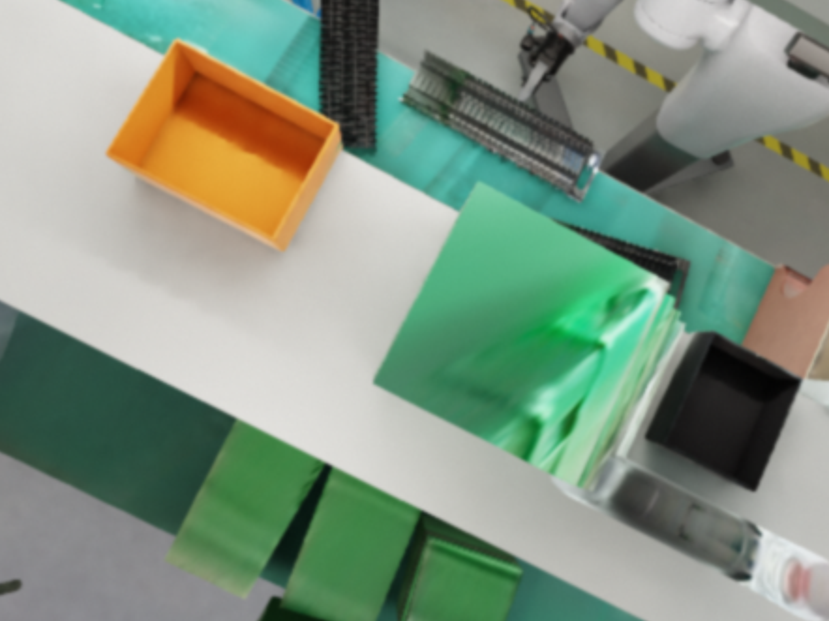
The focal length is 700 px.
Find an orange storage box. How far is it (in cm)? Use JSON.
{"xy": [241, 181], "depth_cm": 100.0}
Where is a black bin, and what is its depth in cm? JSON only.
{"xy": [745, 421], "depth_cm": 105.9}
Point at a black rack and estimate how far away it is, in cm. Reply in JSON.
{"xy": [344, 23], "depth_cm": 150.4}
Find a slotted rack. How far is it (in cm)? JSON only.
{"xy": [464, 113], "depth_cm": 152.0}
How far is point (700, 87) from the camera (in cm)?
119.7
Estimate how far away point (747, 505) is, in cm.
105.3
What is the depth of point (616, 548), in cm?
102.3
